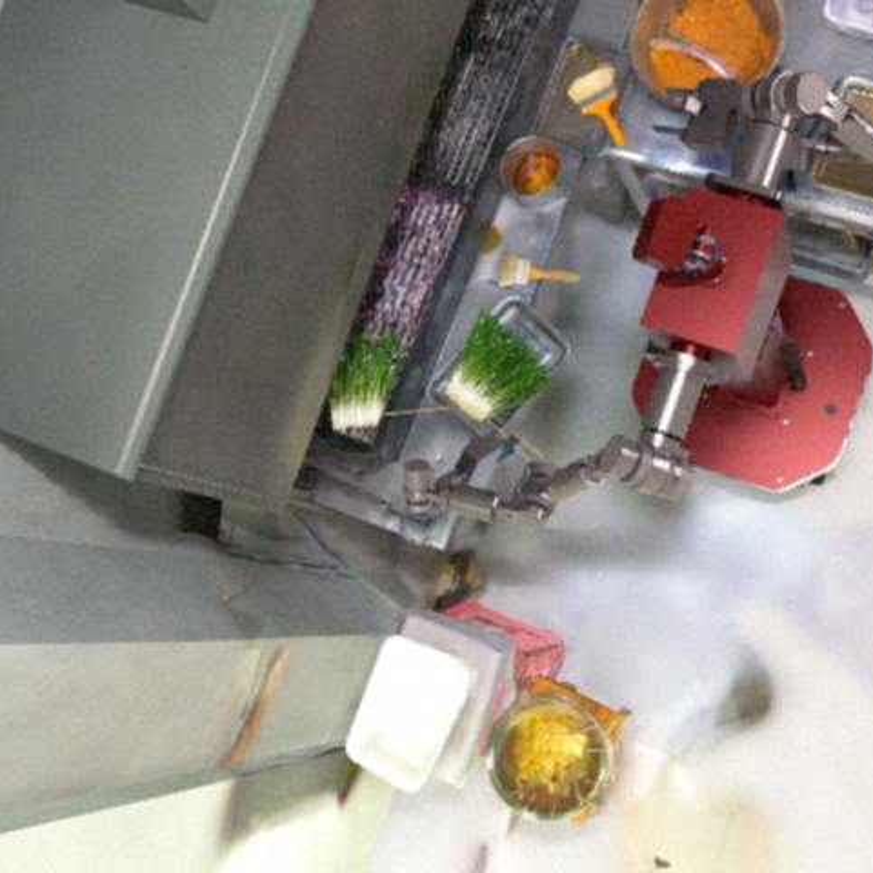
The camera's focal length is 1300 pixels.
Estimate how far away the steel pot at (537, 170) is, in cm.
283.8
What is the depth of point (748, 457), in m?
3.175
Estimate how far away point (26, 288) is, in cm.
200.2
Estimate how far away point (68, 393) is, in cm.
195.5
